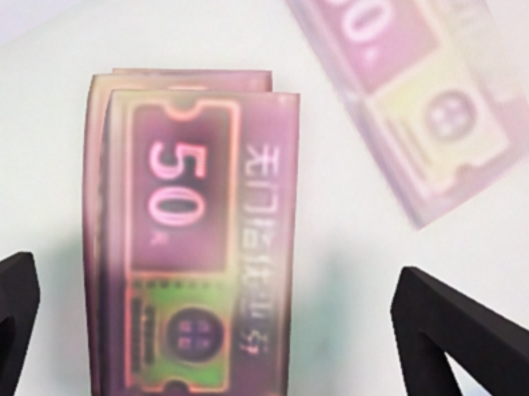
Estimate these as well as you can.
**Give me the depth of the pink coupon near (358, 10).**
Around 7.6 in

**Please state the horizontal and vertical adjustment that aligns the gripper's axis with the pink coupon near (358, 10).**
2.1 in to the right and 1.5 in up

**Could you estimate how far the spot at pixel (225, 112) is from the fingertips of the gripper?**
Around 3.5 in

